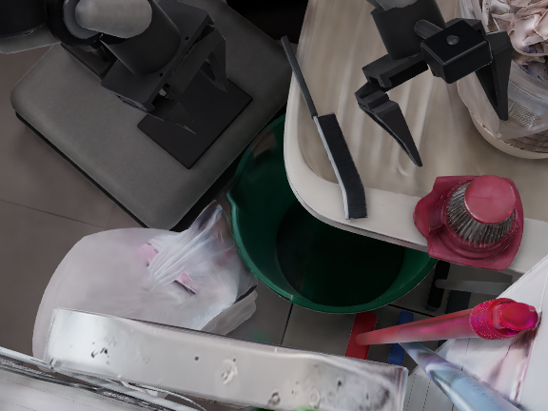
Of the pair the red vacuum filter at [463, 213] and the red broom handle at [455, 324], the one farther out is the red vacuum filter.
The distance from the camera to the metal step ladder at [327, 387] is 60 cm.
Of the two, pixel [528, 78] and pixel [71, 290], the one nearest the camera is pixel [528, 78].
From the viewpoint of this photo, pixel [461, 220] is 82 cm away.
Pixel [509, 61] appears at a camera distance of 74 cm.
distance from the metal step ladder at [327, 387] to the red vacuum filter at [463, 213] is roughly 28 cm
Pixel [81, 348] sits 62 cm from the camera.
